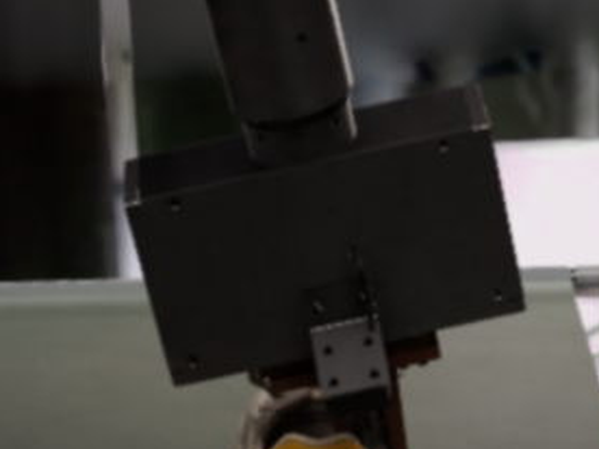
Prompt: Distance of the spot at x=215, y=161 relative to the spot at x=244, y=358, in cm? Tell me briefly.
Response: I get 8.0 centimeters.

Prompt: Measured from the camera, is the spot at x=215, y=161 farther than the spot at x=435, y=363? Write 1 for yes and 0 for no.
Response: 0

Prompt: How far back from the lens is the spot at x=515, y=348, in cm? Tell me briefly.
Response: Maybe 142.2 centimeters.

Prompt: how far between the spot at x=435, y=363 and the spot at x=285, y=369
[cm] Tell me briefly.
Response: The distance is about 33.7 centimeters.

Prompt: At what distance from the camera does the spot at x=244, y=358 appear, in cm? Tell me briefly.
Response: About 107.1 centimeters from the camera.

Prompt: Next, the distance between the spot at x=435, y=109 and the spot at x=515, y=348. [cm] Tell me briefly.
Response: Approximately 38.6 centimeters.

